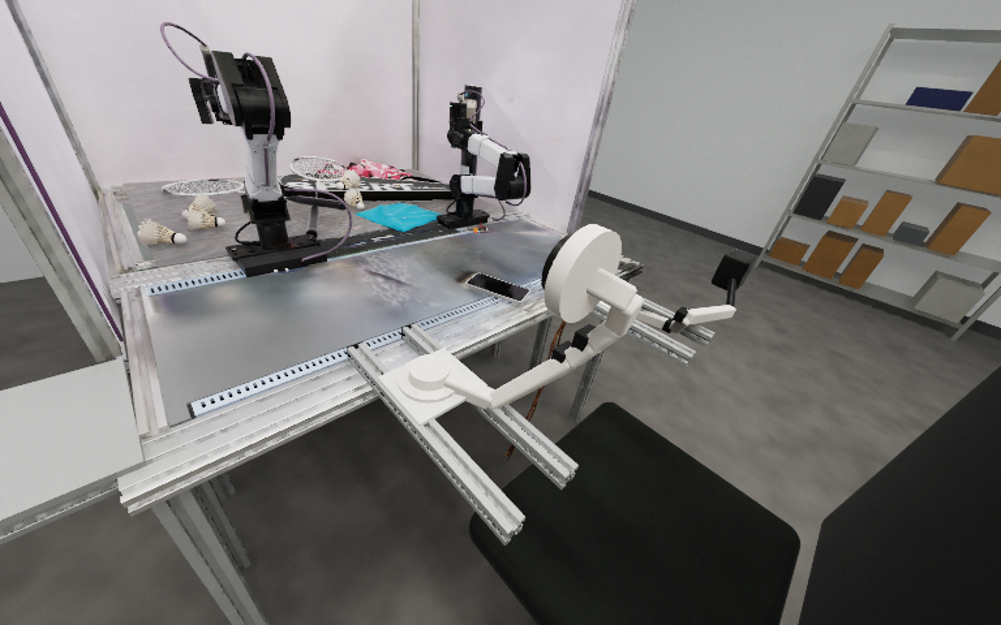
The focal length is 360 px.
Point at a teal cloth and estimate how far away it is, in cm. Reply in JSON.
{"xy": [407, 219], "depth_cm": 124.7}
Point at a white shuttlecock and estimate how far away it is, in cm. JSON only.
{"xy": [160, 231], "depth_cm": 92.1}
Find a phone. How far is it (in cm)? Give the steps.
Location: (510, 292)
Edges: (469, 278), (526, 297)
Size in the image = sqrt((526 - 469)^2 + (297 - 278)^2) = 60 px
Physical size ≈ 15.8 cm
Distance = focal length * physical size / size in the image = 360 * 15.8 / 60 = 94.8 cm
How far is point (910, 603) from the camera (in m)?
0.389
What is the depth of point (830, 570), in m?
0.577
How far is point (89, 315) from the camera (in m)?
0.545
